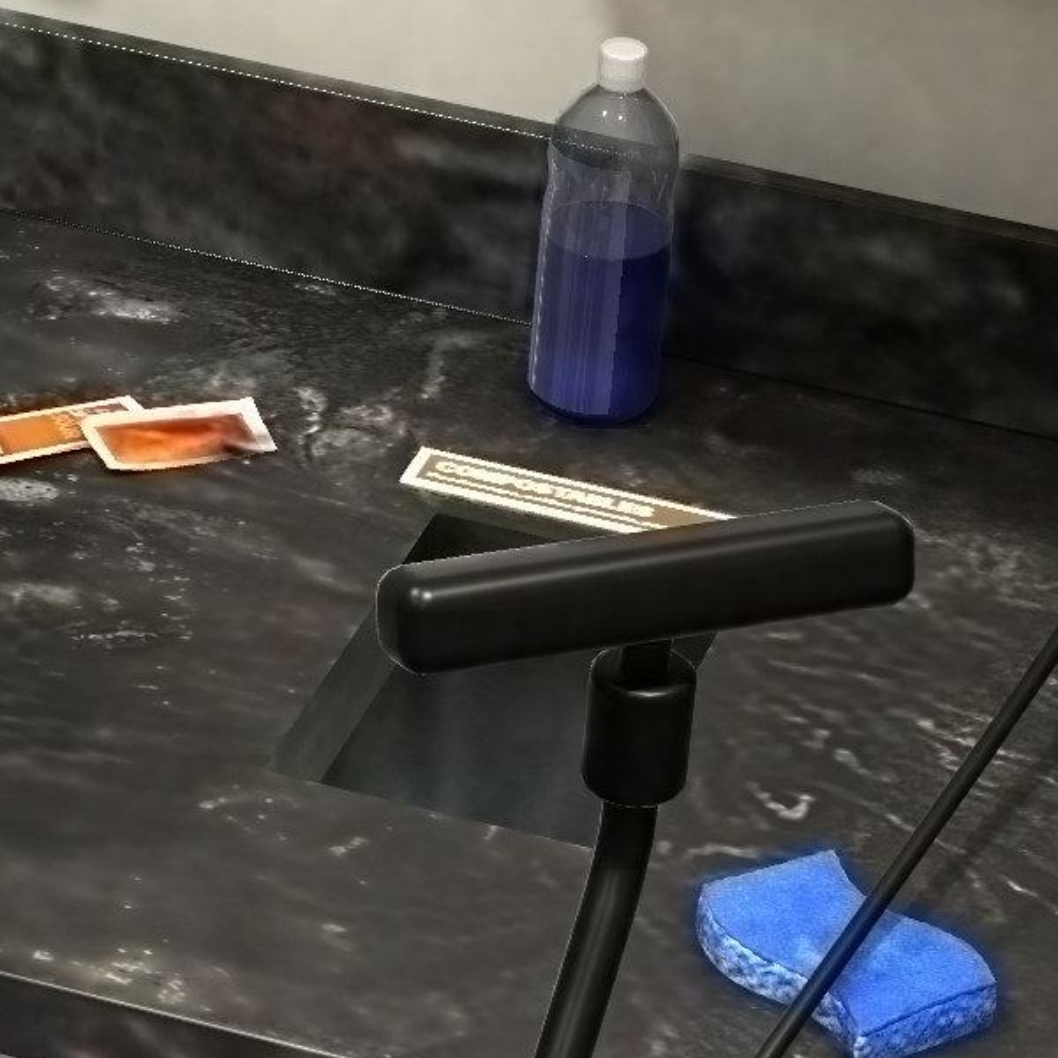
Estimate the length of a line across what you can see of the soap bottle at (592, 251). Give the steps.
True span ≈ 6.0 cm
Opposite edges: (539, 247), (669, 258)
Apparent span = √((669 − 539)² + (258 − 247)²) = 130 px
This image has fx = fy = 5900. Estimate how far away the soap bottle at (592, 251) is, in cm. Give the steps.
Distance = focal length × true span / apparent span = 5900 × 6.0 / 130 = 272.3 cm
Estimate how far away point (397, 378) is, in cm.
275.8
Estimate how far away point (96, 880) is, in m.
2.375
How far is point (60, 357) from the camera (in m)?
2.750
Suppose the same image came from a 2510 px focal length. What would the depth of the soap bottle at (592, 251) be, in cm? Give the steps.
Distance = focal length × true span / apparent span = 2510 × 6.0 / 130 = 115.8 cm
